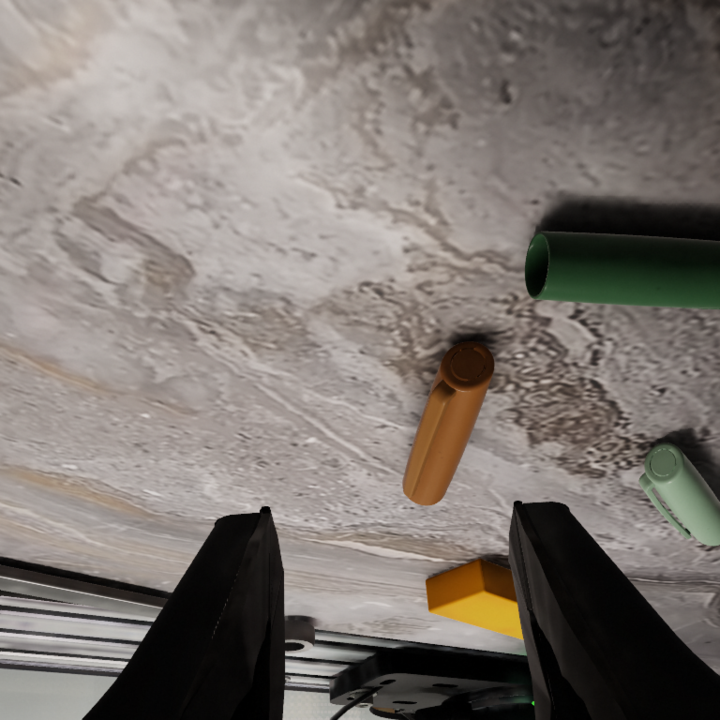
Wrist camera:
Can you estimate how far the pale green pen cap at pixel (677, 483) is from the spot at (274, 143) (meters)?
Answer: 0.145 m.
What depth does the camera see the pale green pen cap at pixel (677, 483) at (meters)?
Answer: 0.190 m.
Determine the additional camera distance of the spot at (382, 684) over the spot at (63, 87). Give it in meters.
Answer: 0.255 m.
what is distance of the spot at (297, 352) to the camera
Give it in meters.
Answer: 0.157 m.
What's the distance to the spot at (618, 188) from the camera position (meters)?
Answer: 0.124 m.
